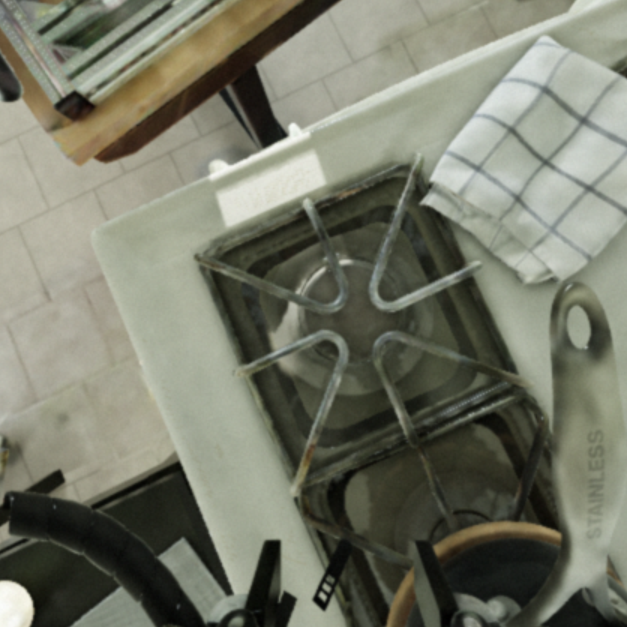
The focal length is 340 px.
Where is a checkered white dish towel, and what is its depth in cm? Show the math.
Pixel: (522, 174)
Edge pixels: (480, 106), (625, 221)
Apparent span = √((625 - 480)² + (221 - 106)²) = 185 px
True span ≈ 14.2 cm
Depth = focal length × true span / apparent span = 340 × 14.2 / 185 = 26.1 cm
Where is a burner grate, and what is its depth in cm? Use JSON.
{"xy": [543, 437], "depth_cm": 25.3}
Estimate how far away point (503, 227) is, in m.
0.29
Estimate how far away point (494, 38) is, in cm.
123.2
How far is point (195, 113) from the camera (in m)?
1.25
